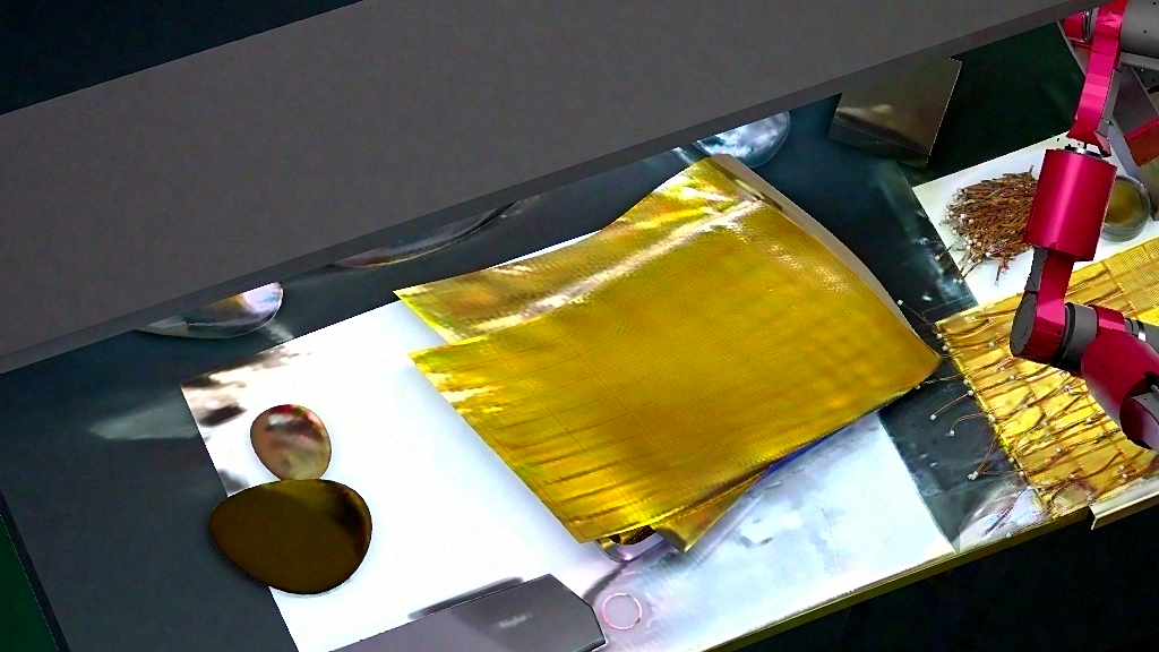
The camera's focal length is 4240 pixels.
Straight-line distance, the dark brown oval disc @ <278, 518> to the shiny gold rectangle @ <617, 440>: 1 ft.
